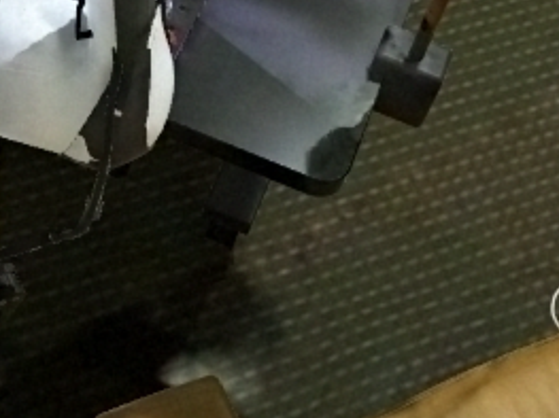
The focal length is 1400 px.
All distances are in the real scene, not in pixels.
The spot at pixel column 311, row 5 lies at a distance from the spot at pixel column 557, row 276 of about 91 cm.
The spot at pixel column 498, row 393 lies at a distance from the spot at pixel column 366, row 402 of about 49 cm.
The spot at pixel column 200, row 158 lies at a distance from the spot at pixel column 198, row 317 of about 26 cm.
